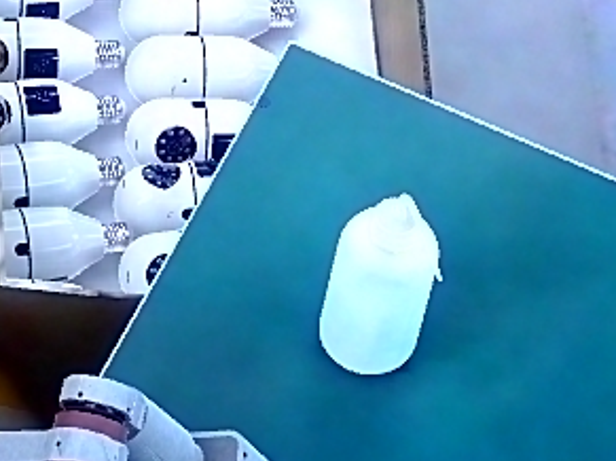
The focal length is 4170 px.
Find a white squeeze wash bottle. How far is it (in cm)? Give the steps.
Position in the image: (373, 299)
Endpoints: (330, 280), (425, 306)
Size in the image = √((425 - 330)² + (306 - 280)²) = 98 px
Real size ≈ 7.1 cm
Distance from the camera = focal length × real size / size in the image = 4170 × 7.1 / 98 = 302.1 cm
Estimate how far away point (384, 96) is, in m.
3.228
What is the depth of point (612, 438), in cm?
306.2
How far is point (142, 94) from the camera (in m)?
3.621
